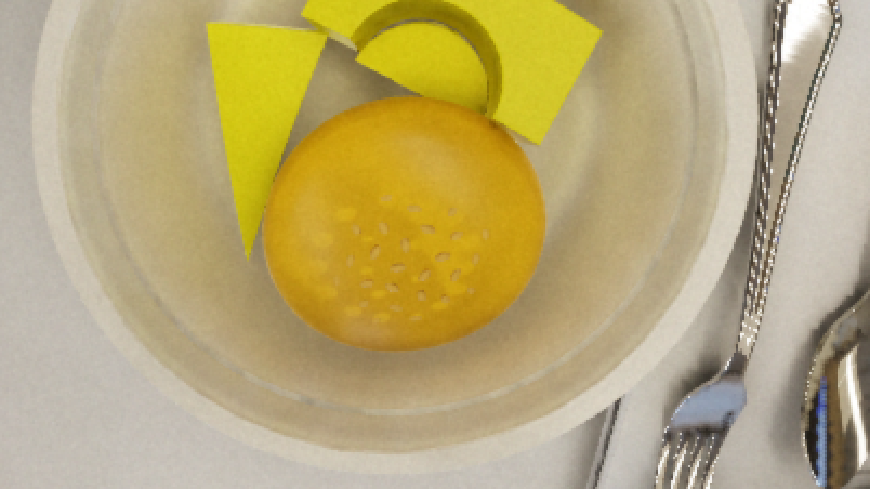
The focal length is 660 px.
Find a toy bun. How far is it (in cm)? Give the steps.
Pixel: (360, 213)
Opposite edges: (264, 241), (545, 206)
Size in the image = √((545 - 264)² + (241 - 206)²) = 283 px
Physical size ≈ 6.6 cm
Depth = focal length · physical size / size in the image = 660 · 6.6 / 283 = 15.4 cm
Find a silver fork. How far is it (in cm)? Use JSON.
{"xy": [803, 50], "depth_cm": 15.5}
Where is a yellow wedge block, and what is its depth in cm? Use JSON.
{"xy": [256, 111], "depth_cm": 14.2}
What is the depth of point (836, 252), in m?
0.180
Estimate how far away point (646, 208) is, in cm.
15.6
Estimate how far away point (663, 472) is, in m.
0.202
